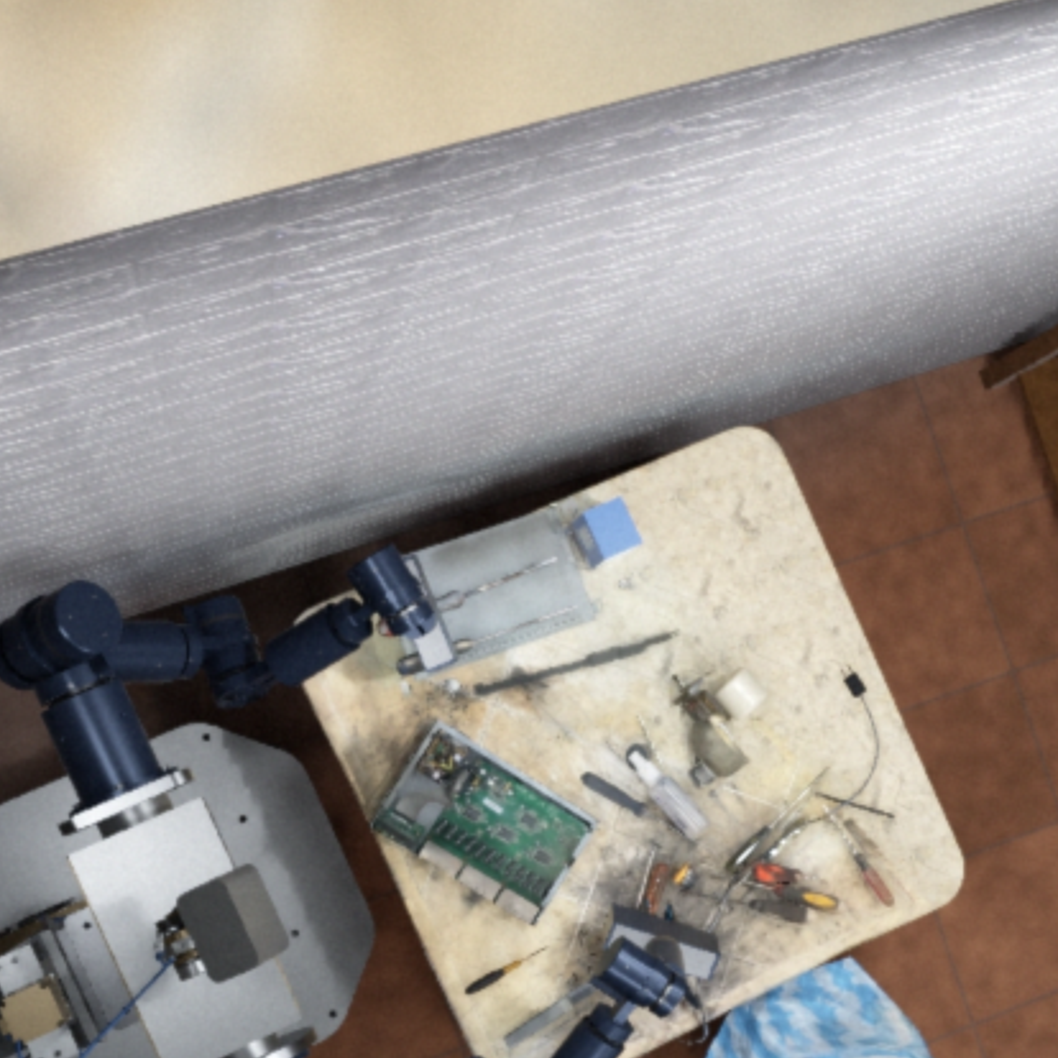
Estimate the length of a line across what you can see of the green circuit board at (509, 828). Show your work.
Actual size ≈ 16.7 cm
Opposite edges: (472, 889), (533, 792)
Size in pixels = √((533 - 472)² + (889 - 792)²) = 115 px
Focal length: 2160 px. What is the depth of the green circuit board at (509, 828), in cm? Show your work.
Depth = focal length · actual size / size in pixels = 2160 · 16.7 / 115 = 313.7 cm
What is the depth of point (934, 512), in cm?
412.8
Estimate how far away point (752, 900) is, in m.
3.253
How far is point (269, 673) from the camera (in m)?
2.870
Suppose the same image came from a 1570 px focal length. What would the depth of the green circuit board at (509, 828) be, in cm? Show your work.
Depth = focal length · actual size / size in pixels = 1570 · 16.7 / 115 = 228.0 cm
